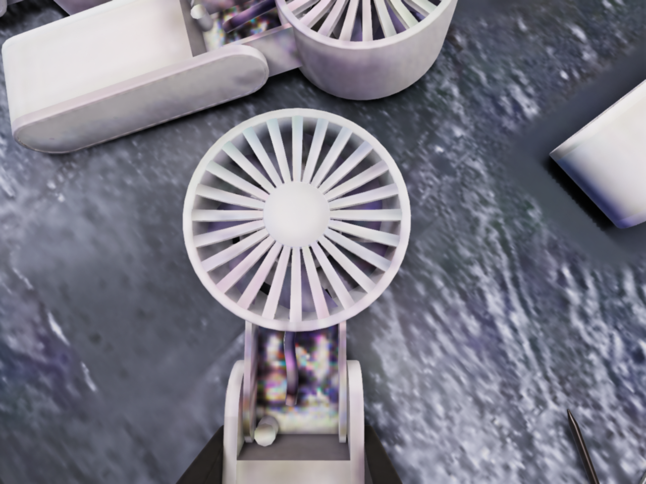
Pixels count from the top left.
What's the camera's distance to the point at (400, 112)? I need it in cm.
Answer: Approx. 15.3 centimetres.
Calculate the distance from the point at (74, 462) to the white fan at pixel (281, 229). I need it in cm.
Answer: Approx. 11.9 centimetres.
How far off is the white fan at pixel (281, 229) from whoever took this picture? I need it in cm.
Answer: Approx. 10.4 centimetres.
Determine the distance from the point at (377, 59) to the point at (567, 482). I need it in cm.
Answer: Approx. 16.1 centimetres.
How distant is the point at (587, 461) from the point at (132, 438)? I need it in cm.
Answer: Approx. 15.8 centimetres.
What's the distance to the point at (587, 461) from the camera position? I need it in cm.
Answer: Approx. 12.2 centimetres.
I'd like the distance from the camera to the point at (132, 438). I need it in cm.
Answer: Approx. 13.4 centimetres.
